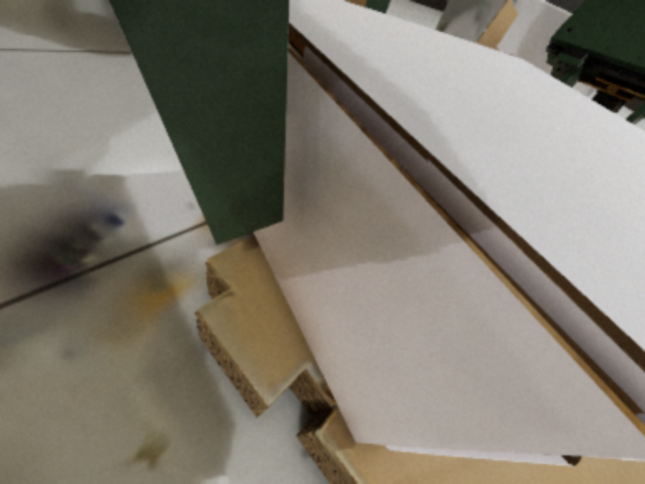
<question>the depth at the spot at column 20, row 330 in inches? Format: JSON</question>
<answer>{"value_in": 5}</answer>
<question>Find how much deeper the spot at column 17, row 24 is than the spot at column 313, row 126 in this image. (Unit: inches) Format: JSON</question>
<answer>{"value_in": 9}</answer>
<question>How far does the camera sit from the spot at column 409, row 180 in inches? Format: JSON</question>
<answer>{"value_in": 2}</answer>
